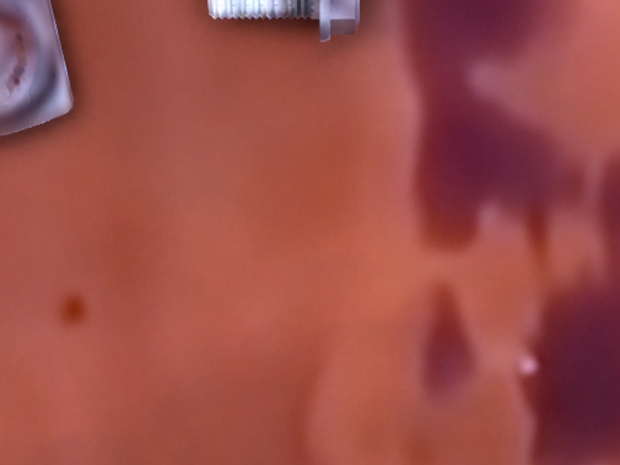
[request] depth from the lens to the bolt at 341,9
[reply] 175 mm
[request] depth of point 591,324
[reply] 231 mm
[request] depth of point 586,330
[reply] 232 mm
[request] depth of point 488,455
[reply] 247 mm
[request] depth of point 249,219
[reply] 206 mm
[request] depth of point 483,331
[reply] 228 mm
